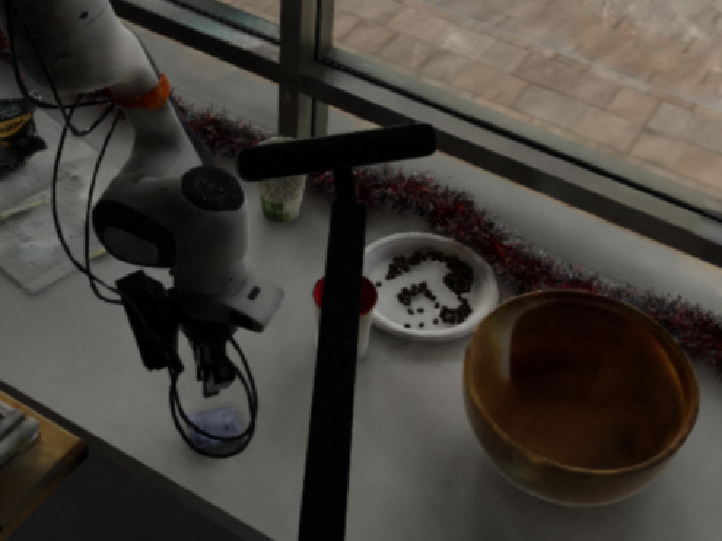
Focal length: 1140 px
The depth of the white plate at (420, 254) is 1.8 m.
Seen from the camera, the red silver tinsel garland at (420, 193) lies at a depth of 1.8 m.
A string stretched from the red silver tinsel garland at (420, 193) to the wooden bowl at (600, 432) would measure 0.5 m.
The wooden bowl at (600, 432) is at a depth of 1.5 m.
From the viewpoint of this photo, the surface at (404, 394) is 1.6 m away.
